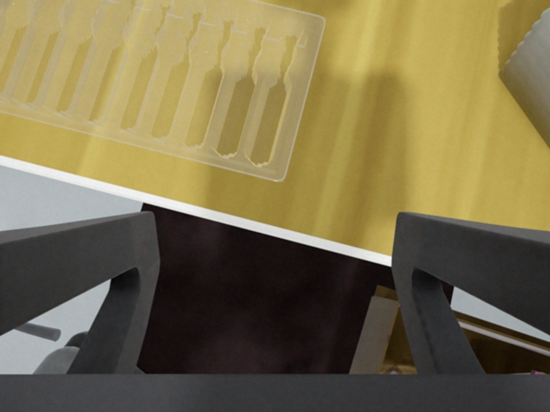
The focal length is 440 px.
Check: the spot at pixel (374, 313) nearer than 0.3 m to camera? No.
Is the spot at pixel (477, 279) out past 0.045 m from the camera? Yes.
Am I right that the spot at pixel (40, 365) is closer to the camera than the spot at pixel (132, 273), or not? No.
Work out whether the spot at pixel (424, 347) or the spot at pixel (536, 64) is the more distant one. The spot at pixel (536, 64).
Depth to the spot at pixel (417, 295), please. 0.086 m.
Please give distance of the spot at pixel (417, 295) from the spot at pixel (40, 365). 0.783 m.
